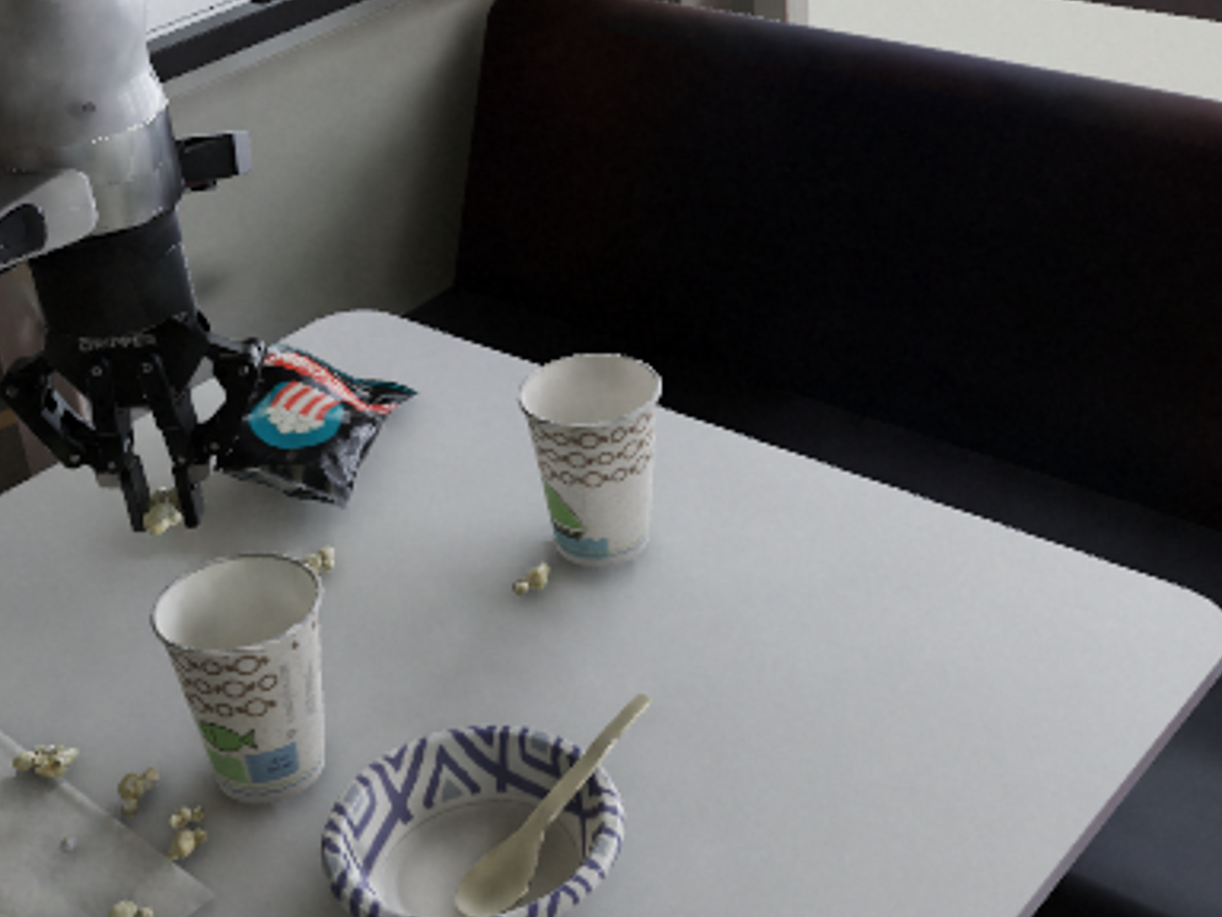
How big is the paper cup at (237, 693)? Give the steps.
Actual size ≈ 13.3 cm
Opposite edges: (234, 554), (240, 802)
Size in the image = √((240 - 234)² + (802 - 554)²) = 248 px
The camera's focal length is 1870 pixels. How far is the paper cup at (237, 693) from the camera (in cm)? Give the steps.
Distance = focal length × actual size / size in the image = 1870 × 13.3 / 248 = 100.3 cm
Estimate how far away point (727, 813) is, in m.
0.976
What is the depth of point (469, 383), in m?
1.397
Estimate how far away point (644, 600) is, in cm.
114.5
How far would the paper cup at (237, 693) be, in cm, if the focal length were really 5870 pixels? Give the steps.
Distance = focal length × actual size / size in the image = 5870 × 13.3 / 248 = 314.8 cm
